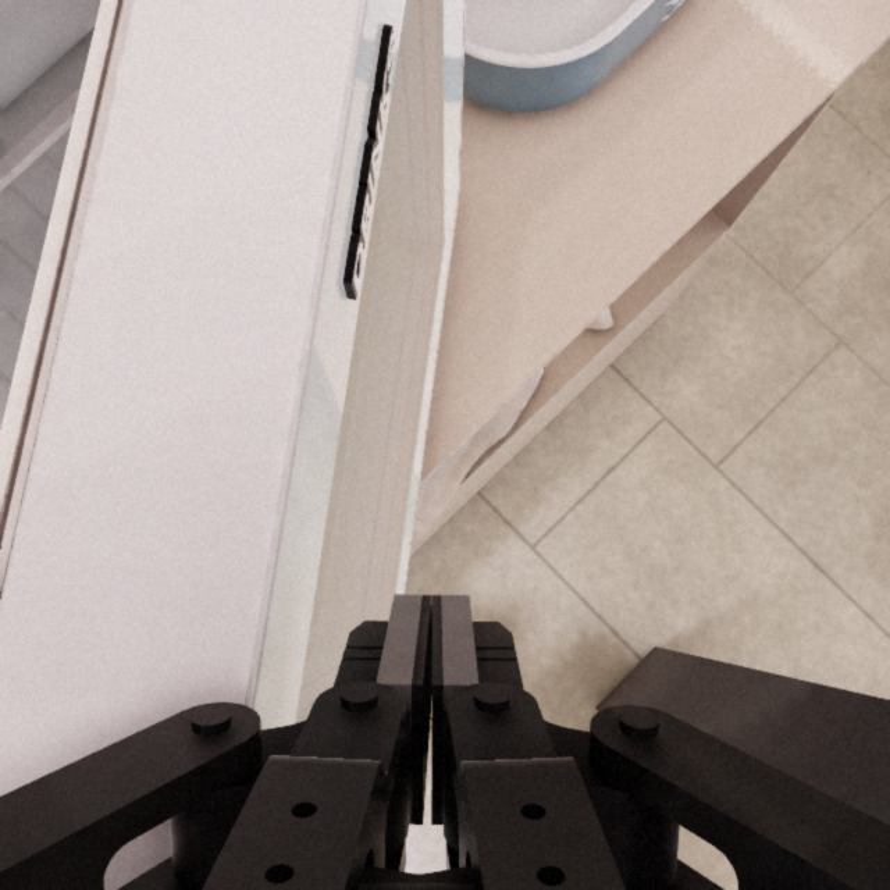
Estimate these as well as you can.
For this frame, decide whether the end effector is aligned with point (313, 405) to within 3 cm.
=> Nope
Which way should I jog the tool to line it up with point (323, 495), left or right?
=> Left, judging by the image.
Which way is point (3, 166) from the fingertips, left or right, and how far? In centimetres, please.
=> 21 cm to the left.
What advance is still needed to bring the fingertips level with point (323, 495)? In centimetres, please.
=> Still 3 cm.
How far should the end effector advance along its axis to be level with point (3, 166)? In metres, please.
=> About 0.29 m along the axis.
